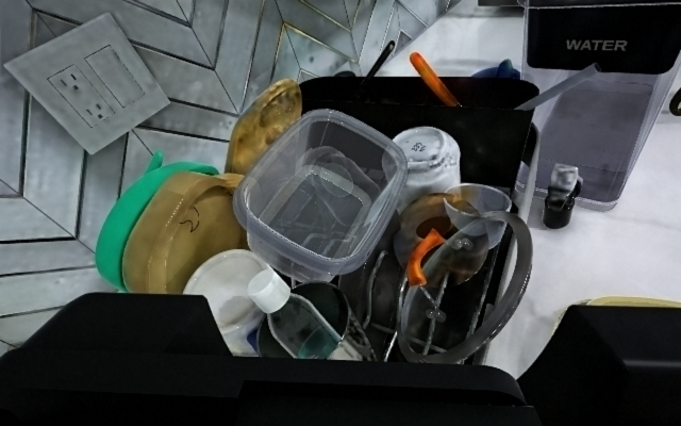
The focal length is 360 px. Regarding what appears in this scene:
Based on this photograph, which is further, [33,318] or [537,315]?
[33,318]

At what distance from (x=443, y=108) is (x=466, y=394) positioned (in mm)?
372

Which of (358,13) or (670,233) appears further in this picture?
(358,13)

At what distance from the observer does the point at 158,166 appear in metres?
0.325

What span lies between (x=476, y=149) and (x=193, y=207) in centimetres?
29.6

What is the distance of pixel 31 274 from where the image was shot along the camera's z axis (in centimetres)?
46.8

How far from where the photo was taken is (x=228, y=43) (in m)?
0.546

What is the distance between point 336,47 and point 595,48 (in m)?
0.494

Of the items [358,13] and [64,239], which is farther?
[358,13]

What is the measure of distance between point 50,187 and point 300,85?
34.3cm

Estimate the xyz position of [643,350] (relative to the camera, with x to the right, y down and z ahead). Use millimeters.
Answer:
(34, 15, 40)

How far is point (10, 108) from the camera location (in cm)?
39.7

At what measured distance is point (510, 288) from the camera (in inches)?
9.27

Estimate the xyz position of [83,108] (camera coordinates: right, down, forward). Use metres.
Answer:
(-0.314, -0.128, 0.438)

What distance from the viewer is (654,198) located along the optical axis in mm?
419

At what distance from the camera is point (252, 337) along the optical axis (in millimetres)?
278

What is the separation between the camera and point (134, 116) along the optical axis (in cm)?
48.4
